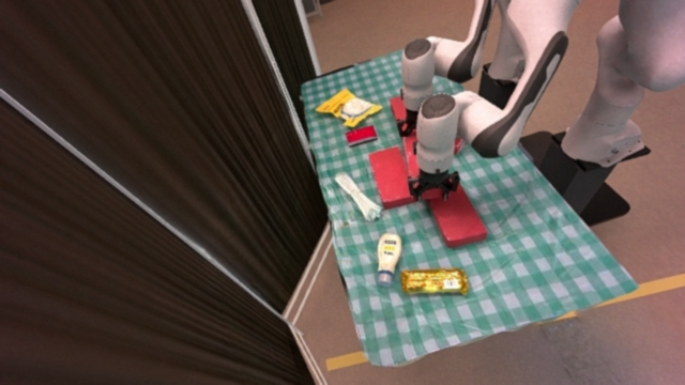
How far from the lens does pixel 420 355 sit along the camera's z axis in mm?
749

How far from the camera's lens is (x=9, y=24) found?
46.0cm

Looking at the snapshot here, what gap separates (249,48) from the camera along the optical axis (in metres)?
0.903

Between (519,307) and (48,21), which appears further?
(519,307)

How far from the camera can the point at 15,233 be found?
340 mm

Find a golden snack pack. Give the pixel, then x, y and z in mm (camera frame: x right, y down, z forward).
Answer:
(447, 280), at (277, 232, 801)

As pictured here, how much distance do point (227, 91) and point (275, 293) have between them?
0.851 metres

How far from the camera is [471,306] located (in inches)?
31.37

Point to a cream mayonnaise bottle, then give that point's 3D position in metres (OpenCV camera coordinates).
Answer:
(393, 248), at (0.149, 0.165, 0.894)

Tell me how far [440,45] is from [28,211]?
89.8 centimetres

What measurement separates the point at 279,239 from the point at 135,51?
81.0cm

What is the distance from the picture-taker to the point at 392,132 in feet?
4.113

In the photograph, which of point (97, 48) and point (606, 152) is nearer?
point (97, 48)

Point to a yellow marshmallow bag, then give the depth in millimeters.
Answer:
[341, 103], 1373 millimeters

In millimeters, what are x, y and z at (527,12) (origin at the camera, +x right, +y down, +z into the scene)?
(340, -332, 561)

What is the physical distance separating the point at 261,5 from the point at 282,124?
73.4cm

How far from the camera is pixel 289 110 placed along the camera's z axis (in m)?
1.139

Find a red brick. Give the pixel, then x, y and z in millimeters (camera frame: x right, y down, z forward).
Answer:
(393, 193), at (168, 2, 1009)

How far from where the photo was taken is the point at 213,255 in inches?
37.00

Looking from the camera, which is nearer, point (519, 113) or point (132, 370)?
point (132, 370)

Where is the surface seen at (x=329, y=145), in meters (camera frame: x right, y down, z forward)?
(-0.056, -0.196, 1.282)
